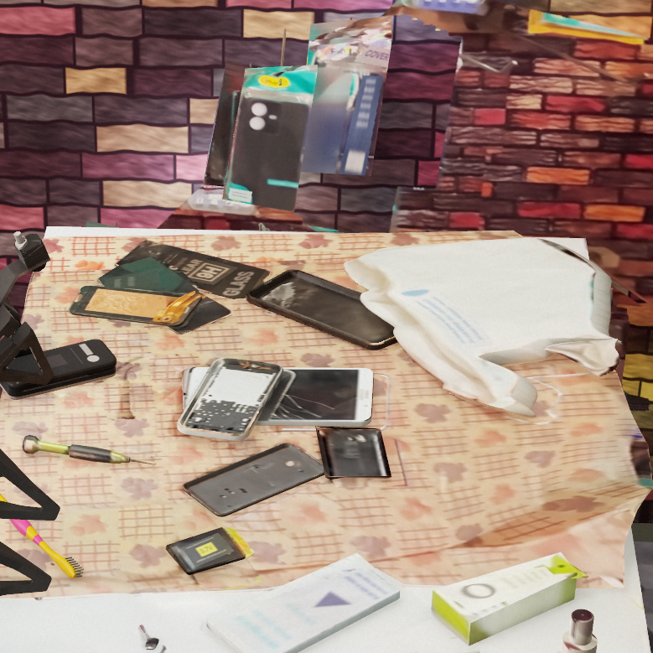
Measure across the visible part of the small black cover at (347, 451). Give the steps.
Real size ≈ 6.4 cm
Edge pixels: (320, 452), (385, 451)
Size in the image = √((385 - 320)² + (452 - 451)²) = 65 px
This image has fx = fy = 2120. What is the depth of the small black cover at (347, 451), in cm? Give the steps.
Depth = focal length × real size / size in the image = 2120 × 6.4 / 65 = 208.7 cm
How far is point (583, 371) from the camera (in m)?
2.198
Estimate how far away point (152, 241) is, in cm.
246.4
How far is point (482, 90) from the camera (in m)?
2.879
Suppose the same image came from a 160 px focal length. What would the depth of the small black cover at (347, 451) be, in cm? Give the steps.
Depth = focal length × real size / size in the image = 160 × 6.4 / 65 = 15.8 cm
